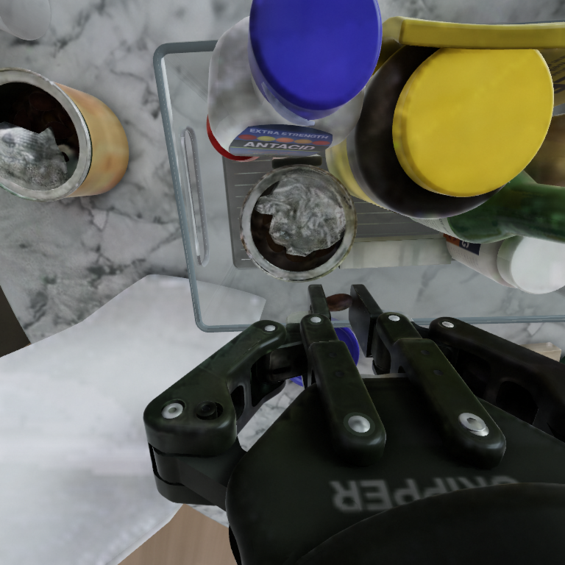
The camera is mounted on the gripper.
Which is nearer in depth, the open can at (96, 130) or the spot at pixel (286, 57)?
The spot at pixel (286, 57).
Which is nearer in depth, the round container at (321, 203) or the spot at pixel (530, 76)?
The spot at pixel (530, 76).
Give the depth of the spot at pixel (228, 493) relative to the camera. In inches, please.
2.6 inches.
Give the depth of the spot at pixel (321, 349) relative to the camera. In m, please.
0.098 meters.
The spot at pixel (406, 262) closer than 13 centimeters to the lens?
No.
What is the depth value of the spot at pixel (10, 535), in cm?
10.4 centimeters.
